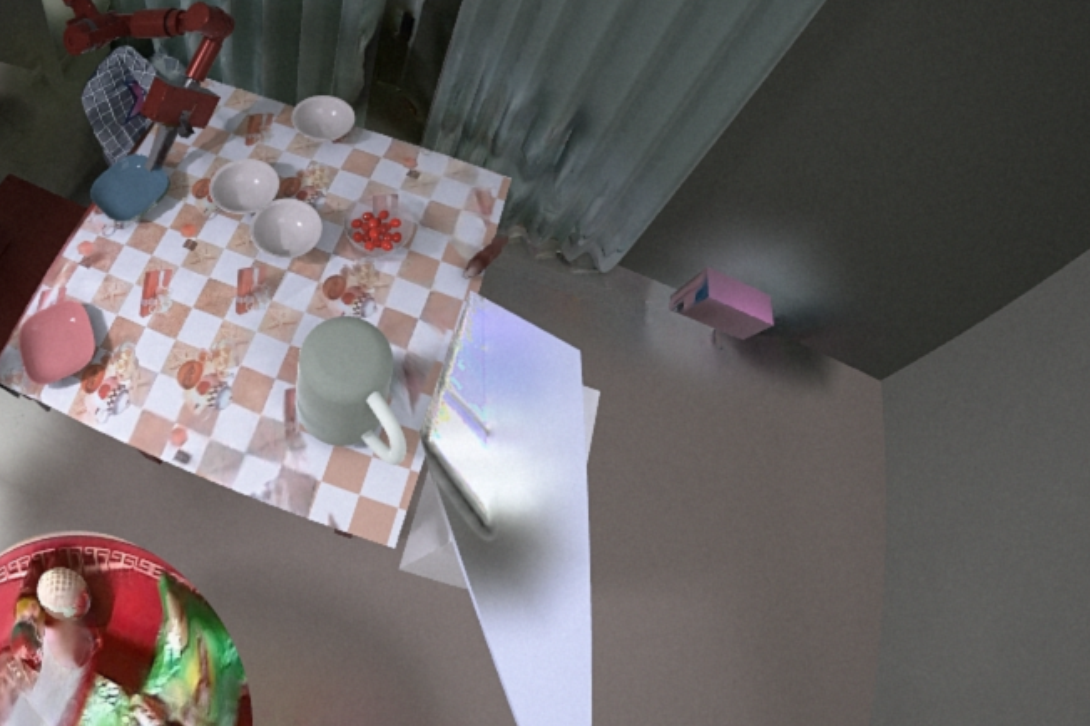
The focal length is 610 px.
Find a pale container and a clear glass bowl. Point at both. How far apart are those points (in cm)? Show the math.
Pale container: pixel (353, 412), depth ≈ 82.7 cm
Clear glass bowl: pixel (382, 204), depth ≈ 115.7 cm
Difference in the image plane ≈ 35.8 cm
Depth difference = 115.7 - 82.7 = 33.0 cm
Straight-line distance = sqrt(difference in the image plane^2 + depth difference^2) = sqrt(35.8^2 + 33.0^2) = 48.7 cm
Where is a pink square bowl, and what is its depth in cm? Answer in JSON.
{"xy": [67, 328], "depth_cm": 90.9}
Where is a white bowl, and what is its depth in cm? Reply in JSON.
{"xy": [280, 240], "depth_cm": 109.7}
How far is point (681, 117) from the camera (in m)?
1.439
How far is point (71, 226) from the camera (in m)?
1.460
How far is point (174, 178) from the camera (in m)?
1.101
